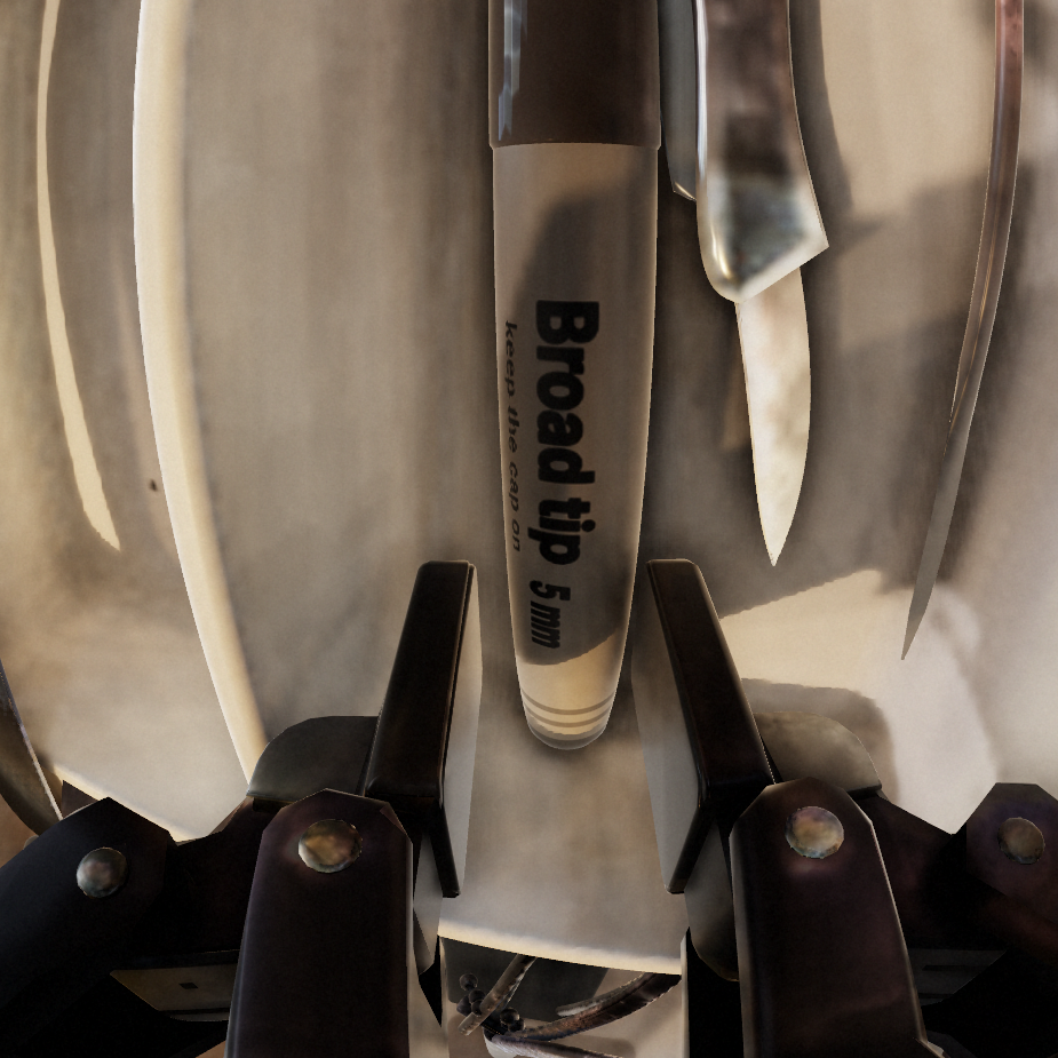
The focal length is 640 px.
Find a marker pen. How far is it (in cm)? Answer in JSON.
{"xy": [557, 326], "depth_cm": 6.4}
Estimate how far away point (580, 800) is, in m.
0.091
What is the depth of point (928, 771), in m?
0.077
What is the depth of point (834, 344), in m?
0.074
